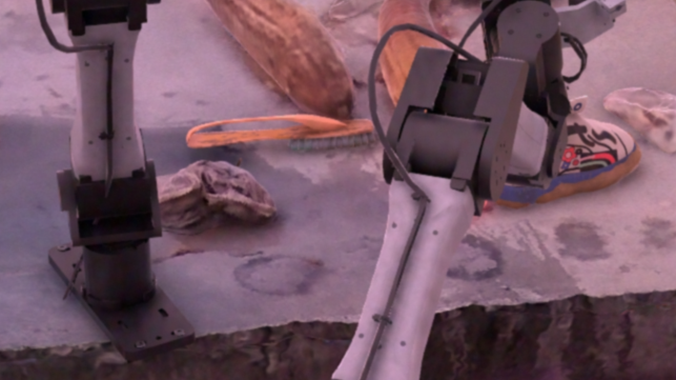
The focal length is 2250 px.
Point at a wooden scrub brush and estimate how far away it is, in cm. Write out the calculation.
Pixel: (328, 131)
Endpoints: (188, 132), (372, 132)
Apparent size = 372 - 188 = 184 px
Real size ≈ 19.2 cm
Depth = focal length · real size / apparent size = 2250 · 19.2 / 184 = 234.8 cm
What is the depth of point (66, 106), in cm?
243.9
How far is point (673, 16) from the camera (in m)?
2.626
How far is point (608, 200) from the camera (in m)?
2.256
